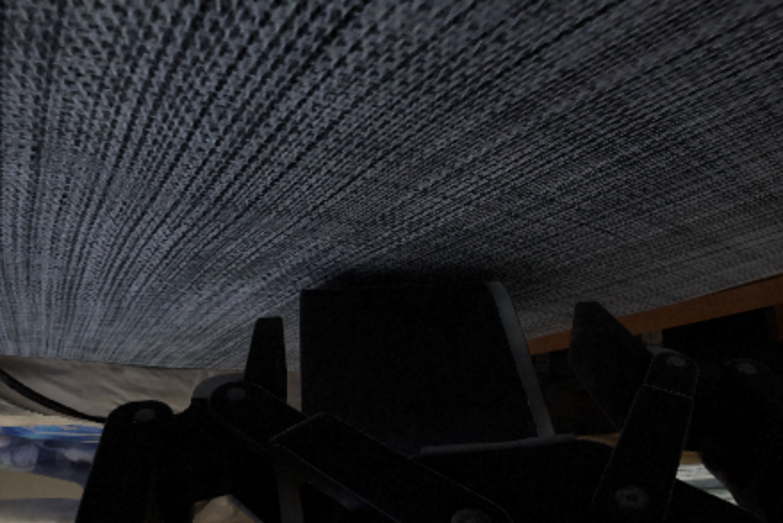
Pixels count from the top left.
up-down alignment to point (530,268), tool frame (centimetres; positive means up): 0.7
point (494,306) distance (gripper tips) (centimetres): 2.7
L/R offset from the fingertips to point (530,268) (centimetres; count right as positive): 4.2
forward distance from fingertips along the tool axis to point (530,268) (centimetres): 2.6
